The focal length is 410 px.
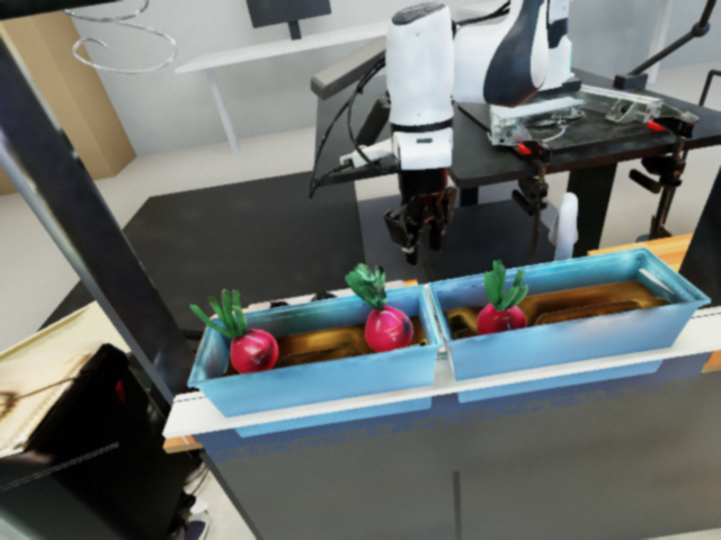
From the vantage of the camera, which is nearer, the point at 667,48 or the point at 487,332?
the point at 487,332

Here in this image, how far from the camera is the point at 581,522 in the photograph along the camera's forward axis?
768mm

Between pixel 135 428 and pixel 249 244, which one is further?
pixel 249 244

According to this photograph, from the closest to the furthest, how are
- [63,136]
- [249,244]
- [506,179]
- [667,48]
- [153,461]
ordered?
[63,136]
[506,179]
[153,461]
[667,48]
[249,244]

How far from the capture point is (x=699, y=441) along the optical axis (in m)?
0.637

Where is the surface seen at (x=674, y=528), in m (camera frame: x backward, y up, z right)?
(-0.813, -0.512, 0.621)

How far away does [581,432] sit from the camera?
0.599 meters

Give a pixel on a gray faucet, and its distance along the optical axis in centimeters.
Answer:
(560, 237), 49.9 centimeters

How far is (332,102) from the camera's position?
1.504 metres

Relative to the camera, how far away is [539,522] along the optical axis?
2.477 feet

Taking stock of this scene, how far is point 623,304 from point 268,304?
560 millimetres

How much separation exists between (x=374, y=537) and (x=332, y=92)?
78.1 centimetres

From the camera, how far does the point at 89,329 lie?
104.2 cm

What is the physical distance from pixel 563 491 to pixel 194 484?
3.020 feet

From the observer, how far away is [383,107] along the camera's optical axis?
83.6 cm

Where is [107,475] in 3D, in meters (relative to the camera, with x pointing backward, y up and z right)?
(-0.749, -0.375, -0.461)

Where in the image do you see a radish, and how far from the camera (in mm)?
(386, 322), 451 mm

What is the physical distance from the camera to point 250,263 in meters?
1.989

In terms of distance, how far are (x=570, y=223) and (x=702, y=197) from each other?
1.973 m
